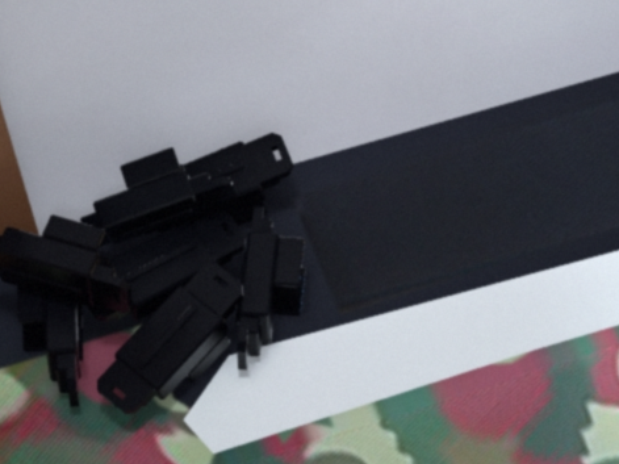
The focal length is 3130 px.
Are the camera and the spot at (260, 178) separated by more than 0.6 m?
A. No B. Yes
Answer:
B.
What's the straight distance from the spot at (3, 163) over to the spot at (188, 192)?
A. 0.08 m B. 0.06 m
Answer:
A.
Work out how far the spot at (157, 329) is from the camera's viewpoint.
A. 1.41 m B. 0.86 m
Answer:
A.
